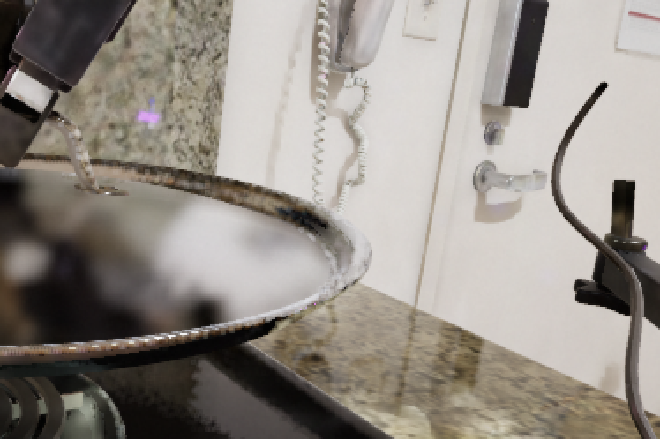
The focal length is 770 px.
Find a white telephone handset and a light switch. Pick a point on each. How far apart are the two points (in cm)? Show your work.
White telephone handset: at (375, 6), depth ≈ 93.0 cm
Light switch: at (417, 9), depth ≈ 106.8 cm
Gap across the image ≈ 9.4 cm
Depth gap = 106.8 − 93.0 = 13.8 cm
Total distance = √(gap across the image² + depth gap²) = √(9.4² + 13.8²) = 16.7 cm
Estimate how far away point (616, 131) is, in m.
1.416
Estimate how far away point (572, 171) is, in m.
1.375
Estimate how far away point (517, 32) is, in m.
1.149
